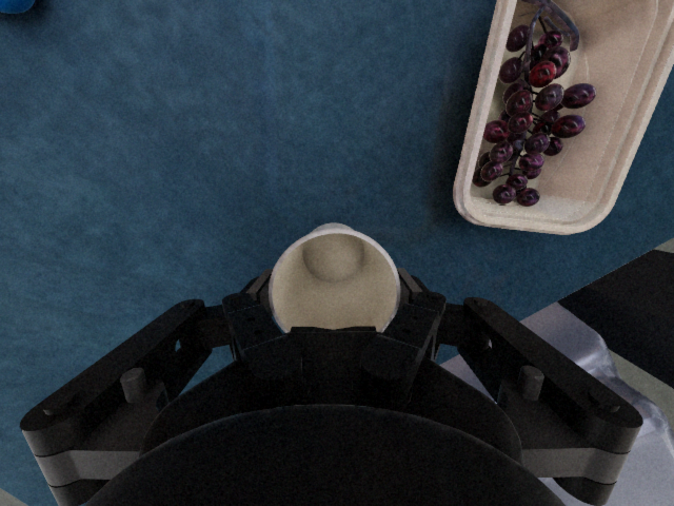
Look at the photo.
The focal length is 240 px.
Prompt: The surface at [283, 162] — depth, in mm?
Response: Maybe 232 mm.

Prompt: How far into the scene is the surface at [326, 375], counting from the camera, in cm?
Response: It's roughly 6.5 cm from the lens.

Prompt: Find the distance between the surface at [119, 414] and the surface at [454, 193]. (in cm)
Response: That's roughly 21.7 cm.

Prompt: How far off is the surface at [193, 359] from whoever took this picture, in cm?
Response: Approximately 9.8 cm.

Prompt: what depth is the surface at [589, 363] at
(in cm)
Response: Around 35.3 cm.

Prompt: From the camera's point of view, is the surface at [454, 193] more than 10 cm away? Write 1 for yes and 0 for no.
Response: 1

